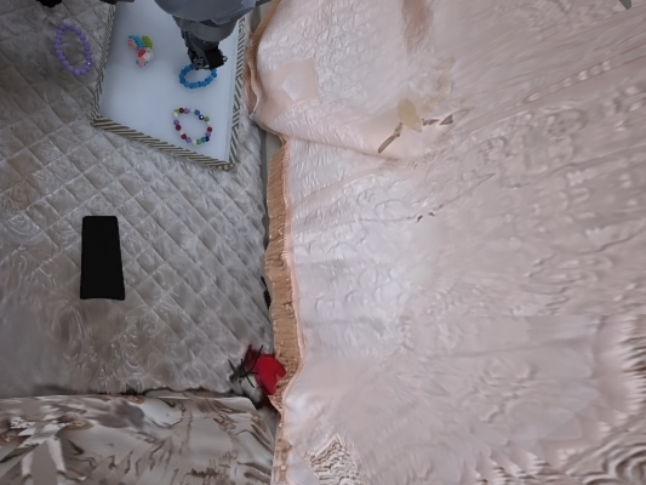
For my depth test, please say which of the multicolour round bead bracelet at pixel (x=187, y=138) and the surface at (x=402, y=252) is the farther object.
the multicolour round bead bracelet at pixel (x=187, y=138)
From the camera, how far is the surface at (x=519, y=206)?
71.9 cm
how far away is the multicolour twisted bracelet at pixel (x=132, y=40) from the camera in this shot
95.8 cm
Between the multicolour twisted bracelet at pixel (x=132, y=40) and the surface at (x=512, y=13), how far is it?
58.5 cm
